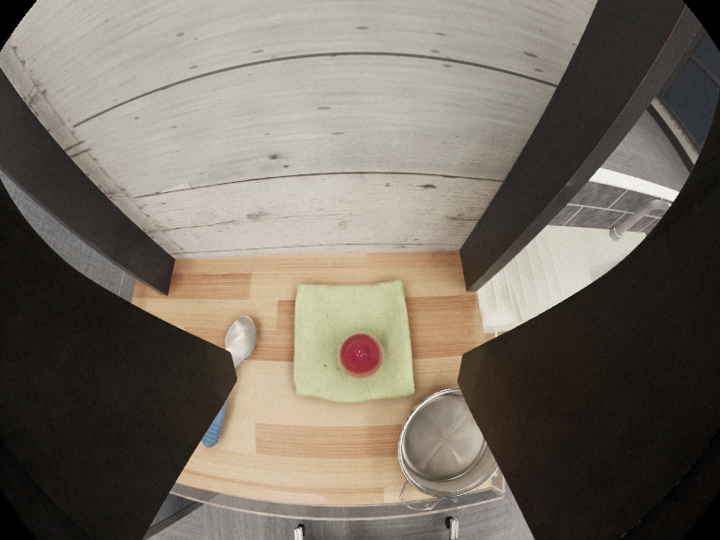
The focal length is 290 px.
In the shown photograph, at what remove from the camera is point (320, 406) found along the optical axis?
9.47 inches

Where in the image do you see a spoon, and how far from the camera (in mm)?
[247, 334], 262 mm

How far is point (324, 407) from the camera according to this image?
0.240 meters

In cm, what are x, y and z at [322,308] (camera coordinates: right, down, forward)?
(-3.5, 3.6, 26.8)

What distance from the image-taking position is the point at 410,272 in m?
0.292

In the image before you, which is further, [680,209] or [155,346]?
[155,346]

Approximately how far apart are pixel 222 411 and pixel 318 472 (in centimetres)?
10.3

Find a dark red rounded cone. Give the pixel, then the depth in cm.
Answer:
(368, 355), 21.3 cm

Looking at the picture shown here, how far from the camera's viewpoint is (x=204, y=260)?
0.295m

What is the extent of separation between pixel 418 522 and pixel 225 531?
2.014 ft

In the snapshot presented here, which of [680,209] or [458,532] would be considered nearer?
[680,209]

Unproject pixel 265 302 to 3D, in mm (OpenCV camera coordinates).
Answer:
(-94, 32, 278)

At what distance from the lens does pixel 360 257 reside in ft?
0.977

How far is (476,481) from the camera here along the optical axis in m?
0.188

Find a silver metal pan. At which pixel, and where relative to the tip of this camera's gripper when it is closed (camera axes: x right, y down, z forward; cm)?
[445, 435], offset (8.3, 12.0, 14.2)

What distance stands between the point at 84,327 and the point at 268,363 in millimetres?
242

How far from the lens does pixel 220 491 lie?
201 millimetres

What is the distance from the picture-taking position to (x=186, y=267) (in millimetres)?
292

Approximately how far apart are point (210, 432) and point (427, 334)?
0.227m

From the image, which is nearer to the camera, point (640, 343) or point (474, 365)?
point (640, 343)
